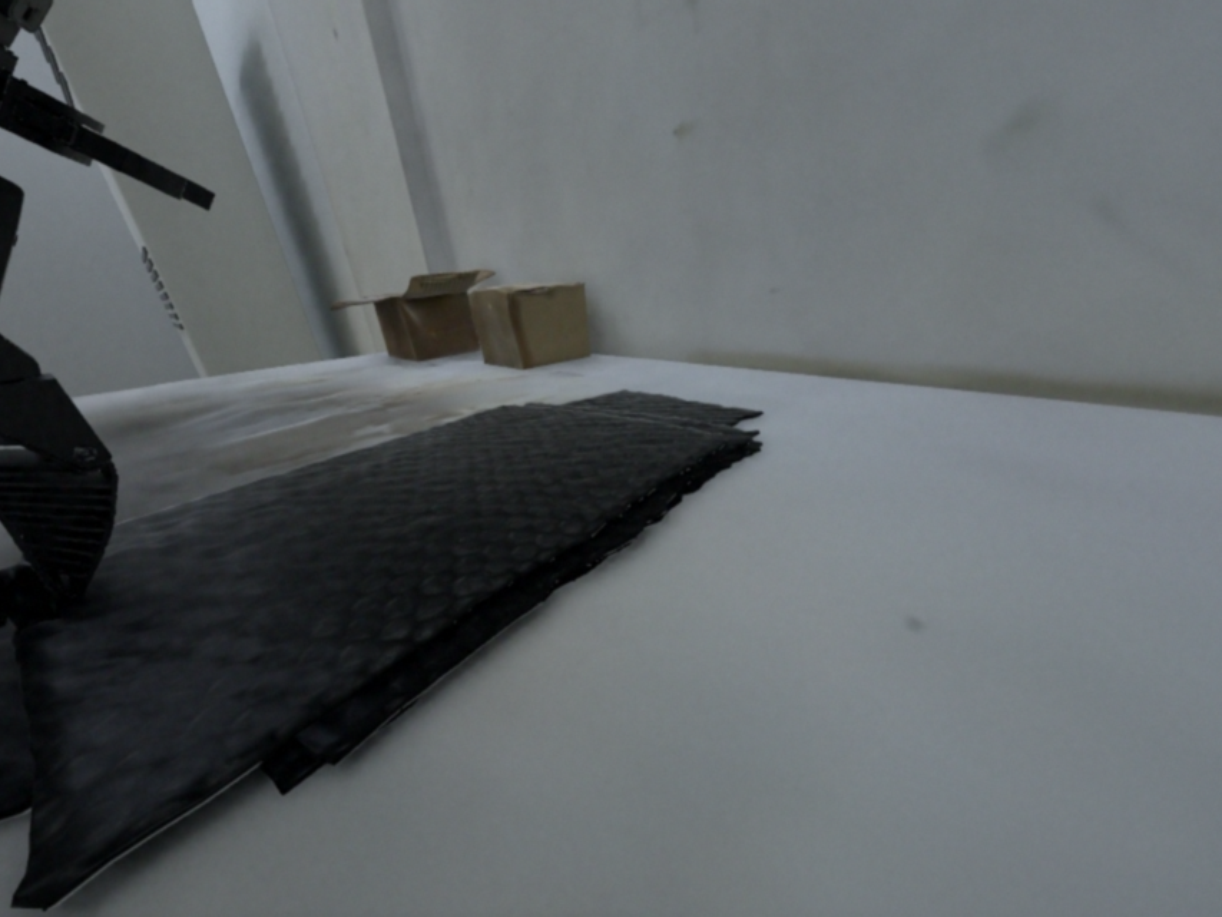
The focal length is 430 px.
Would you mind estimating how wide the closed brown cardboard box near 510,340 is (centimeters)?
16.1
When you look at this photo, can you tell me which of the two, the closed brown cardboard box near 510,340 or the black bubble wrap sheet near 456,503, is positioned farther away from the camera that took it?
closed brown cardboard box
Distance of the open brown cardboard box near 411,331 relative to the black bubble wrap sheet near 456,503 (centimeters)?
63.3
